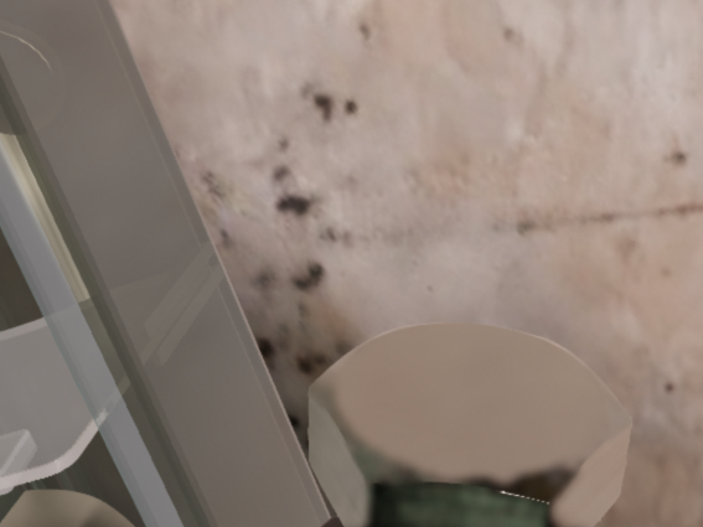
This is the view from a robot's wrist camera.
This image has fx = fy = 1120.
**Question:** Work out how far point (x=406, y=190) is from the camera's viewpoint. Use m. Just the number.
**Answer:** 0.157

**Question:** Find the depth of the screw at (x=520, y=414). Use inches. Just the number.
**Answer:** 3.5

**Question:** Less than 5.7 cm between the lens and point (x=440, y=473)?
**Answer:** no

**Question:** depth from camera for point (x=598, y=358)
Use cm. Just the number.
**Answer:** 16.2

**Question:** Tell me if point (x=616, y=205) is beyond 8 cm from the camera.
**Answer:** yes

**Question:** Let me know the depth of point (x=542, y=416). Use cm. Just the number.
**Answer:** 9.0

